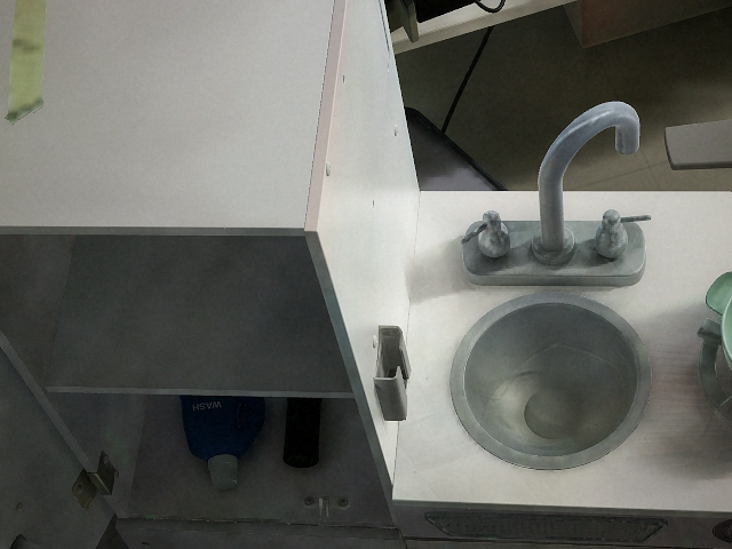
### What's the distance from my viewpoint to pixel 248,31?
1.05 m.

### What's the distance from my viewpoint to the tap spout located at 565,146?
1.24 m.

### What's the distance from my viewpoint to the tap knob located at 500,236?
1.34 m.

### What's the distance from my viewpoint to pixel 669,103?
2.51 m.

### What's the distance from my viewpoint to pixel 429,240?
1.40 m.

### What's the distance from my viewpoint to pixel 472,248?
1.37 m.

